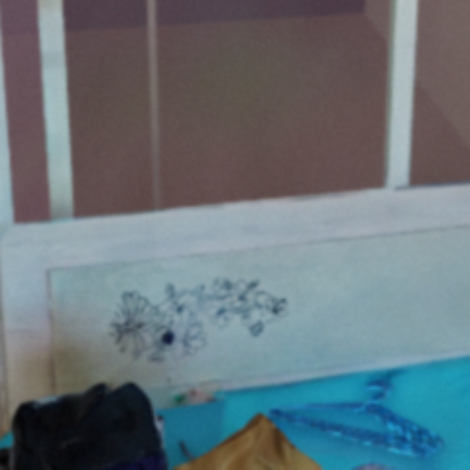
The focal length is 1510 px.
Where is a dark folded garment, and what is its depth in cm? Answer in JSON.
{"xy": [61, 425], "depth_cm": 281.2}
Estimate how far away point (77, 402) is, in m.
2.860
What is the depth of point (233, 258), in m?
3.268
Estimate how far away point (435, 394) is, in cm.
342.8
